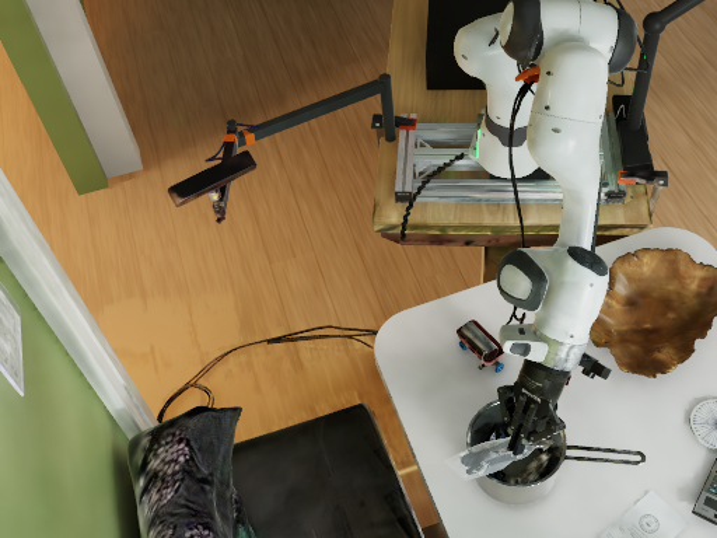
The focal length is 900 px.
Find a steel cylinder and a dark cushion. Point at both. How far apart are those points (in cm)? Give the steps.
Steel cylinder: at (492, 349), depth: about 173.7 cm
Dark cushion: at (171, 470), depth: about 169.7 cm
Offset across the image: about 65.2 cm
Depth offset = 173.7 - 169.7 = 4.0 cm
Total distance = sqrt(offset across the image^2 + depth offset^2) = sqrt(65.2^2 + 4.0^2) = 65.3 cm
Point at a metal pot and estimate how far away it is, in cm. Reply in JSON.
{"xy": [541, 484], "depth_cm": 153.2}
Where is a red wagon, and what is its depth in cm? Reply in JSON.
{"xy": [493, 363], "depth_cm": 175.6}
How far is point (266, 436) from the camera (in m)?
1.970
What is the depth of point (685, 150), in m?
3.077
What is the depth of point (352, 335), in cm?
273.1
